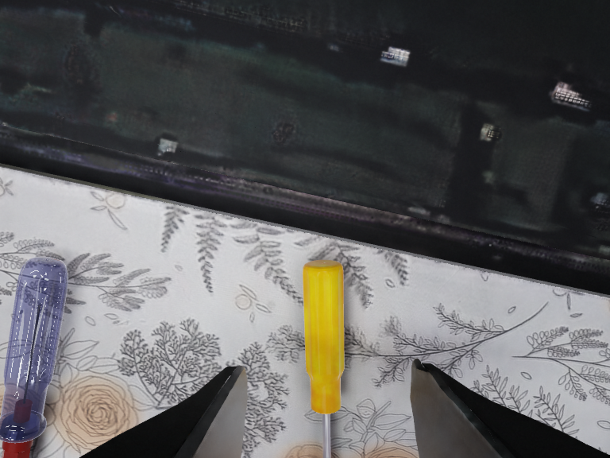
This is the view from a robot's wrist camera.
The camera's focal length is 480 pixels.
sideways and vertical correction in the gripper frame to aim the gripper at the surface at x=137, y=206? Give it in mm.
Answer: Move 82 millimetres left and 64 millimetres up.
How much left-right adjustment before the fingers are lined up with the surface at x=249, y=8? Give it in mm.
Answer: About 30 millimetres left.
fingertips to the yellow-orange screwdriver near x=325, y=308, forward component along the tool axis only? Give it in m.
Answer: About 0.073 metres along the axis.
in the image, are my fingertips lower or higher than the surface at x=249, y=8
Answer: In the image, the fingertips appear lower than the surface at x=249, y=8.
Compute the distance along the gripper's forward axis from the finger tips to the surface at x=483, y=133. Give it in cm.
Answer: Around 7.9 centimetres forward.
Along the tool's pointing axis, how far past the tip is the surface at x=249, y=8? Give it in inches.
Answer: Estimated 2.7 inches.
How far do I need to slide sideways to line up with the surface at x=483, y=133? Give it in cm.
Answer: About 7.2 centimetres right, I think.
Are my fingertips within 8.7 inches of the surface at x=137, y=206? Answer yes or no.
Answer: yes
